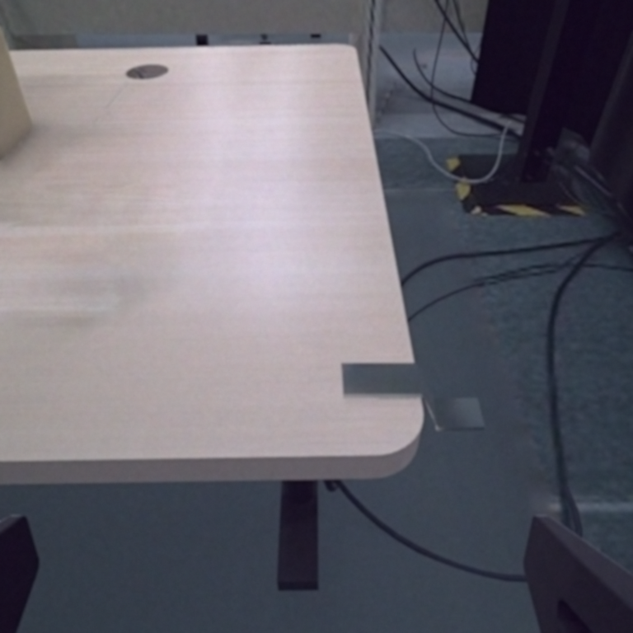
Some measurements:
Please tell me whether the spot at (297,522) or the spot at (36,334) is farther from the camera.

the spot at (297,522)

How far is the spot at (364,320) from me, looking through this camera?

approx. 31.6 cm

what depth is the spot at (349,300) at

approx. 32.9 cm

Looking at this photo, is the spot at (25,105) or the spot at (317,428) farther from where the picture was taken?

the spot at (25,105)

In this picture, how far from the camera is the spot at (316,362)?

approx. 29.3 cm

Estimate how far the spot at (25,105) lies from the spot at (364,320) in the physical scene.

approx. 41.0 cm

What's the 3D distance the spot at (349,300) to the spot at (297,522)?

approx. 60.0 cm

